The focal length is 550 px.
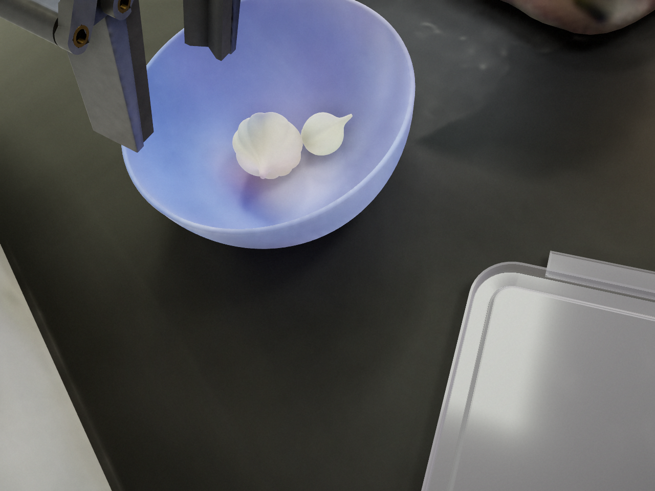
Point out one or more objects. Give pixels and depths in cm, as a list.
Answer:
- small garlic [326,127]: 31.0 cm

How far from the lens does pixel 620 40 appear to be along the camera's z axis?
331mm

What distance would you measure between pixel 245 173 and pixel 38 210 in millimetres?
144

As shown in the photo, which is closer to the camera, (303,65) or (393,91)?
(393,91)

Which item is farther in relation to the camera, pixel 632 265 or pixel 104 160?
pixel 104 160

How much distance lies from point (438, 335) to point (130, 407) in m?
0.166

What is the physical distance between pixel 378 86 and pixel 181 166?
0.122 m

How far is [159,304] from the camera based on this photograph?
31.4 centimetres

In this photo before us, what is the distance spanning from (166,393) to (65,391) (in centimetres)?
5.9

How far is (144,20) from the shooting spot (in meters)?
0.424

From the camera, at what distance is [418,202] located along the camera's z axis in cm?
31.1

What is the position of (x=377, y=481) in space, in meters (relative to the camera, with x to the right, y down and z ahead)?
(0.023, 0.109, 0.253)

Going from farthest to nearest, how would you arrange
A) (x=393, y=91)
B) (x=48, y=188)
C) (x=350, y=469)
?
(x=48, y=188), (x=393, y=91), (x=350, y=469)

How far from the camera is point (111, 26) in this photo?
0.535 feet

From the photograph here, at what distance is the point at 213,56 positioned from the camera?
32.5 cm

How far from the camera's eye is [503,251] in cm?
28.8

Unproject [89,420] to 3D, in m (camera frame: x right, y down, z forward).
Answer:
(-0.127, 0.093, 0.292)

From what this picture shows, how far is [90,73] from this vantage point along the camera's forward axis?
0.185 meters
